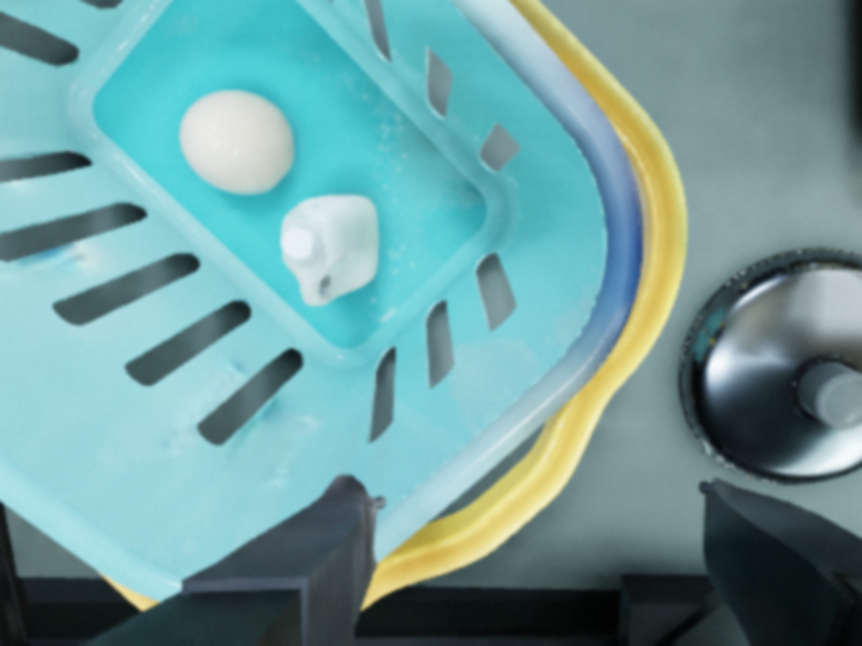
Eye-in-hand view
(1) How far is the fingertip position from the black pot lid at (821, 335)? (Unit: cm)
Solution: 21.2 centimeters.
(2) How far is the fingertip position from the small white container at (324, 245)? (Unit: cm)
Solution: 13.5 centimeters.
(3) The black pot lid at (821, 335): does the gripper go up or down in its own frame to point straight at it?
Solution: Down.
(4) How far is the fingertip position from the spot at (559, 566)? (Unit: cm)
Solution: 23.6 centimeters.
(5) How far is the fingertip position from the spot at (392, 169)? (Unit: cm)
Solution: 18.9 centimeters.
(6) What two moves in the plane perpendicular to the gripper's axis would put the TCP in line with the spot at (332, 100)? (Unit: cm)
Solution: Left by 7.6 centimeters; up by 5.5 centimeters.
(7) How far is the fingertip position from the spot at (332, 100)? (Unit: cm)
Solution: 20.8 centimeters.
